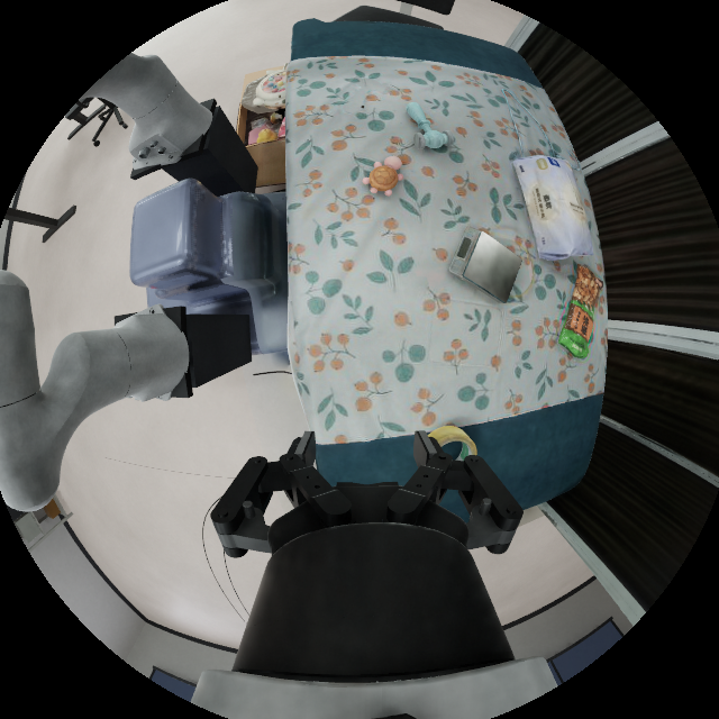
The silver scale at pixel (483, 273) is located 36 centimeters from the end effector's fingertips.
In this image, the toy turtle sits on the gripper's right.
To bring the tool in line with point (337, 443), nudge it left.
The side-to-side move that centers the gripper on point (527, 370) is 33 centimeters to the right.
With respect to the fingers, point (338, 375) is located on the left.
